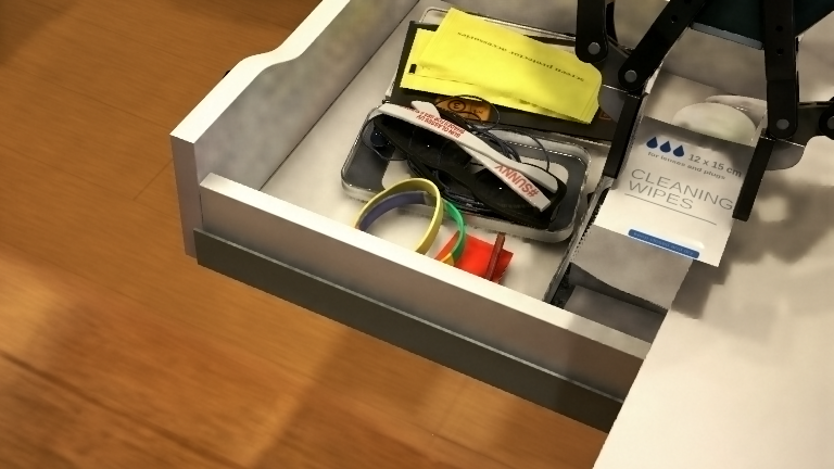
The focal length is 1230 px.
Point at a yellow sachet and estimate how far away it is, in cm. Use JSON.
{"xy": [412, 76], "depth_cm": 84.8}
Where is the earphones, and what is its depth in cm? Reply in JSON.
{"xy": [450, 195], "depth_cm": 77.4}
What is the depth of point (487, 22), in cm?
88.1
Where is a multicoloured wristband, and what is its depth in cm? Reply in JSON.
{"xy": [373, 211], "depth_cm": 76.4}
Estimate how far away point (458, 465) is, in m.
1.364
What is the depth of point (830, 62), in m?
0.673
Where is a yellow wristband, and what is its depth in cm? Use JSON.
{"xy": [414, 182], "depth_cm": 76.3}
